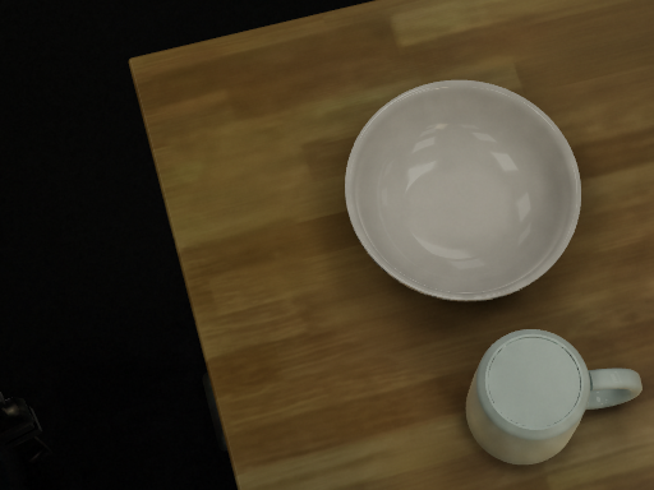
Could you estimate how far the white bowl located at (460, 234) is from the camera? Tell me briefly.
Estimated at 38.3 inches.
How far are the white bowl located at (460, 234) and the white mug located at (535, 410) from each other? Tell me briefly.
About 6.5 inches.
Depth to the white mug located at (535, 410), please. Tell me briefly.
It's about 33.6 inches away.
